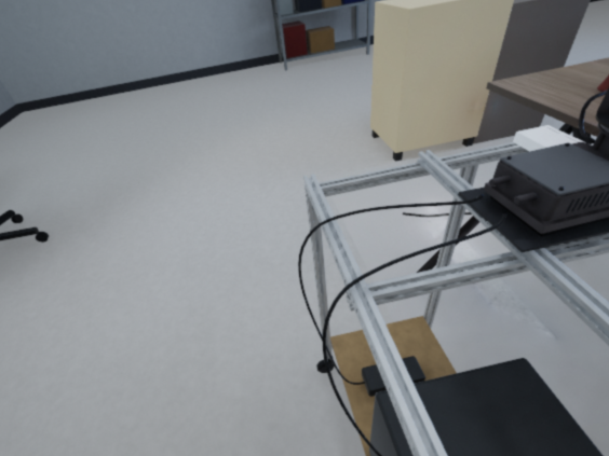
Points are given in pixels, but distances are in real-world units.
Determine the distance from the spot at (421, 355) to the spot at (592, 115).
62.3 centimeters
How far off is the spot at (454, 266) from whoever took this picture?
39.6 centimeters
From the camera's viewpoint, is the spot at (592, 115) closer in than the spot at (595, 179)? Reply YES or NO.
NO
